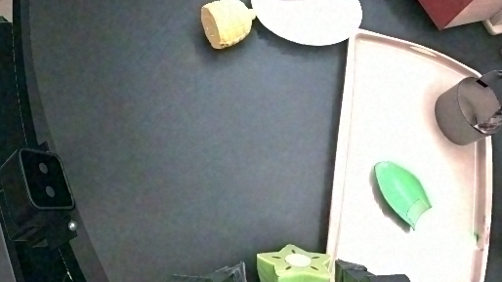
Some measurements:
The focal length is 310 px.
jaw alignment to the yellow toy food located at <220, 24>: 0.05m to the left, 0.17m up
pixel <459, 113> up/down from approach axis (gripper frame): 0.11m up
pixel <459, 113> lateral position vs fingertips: 0.13m to the right
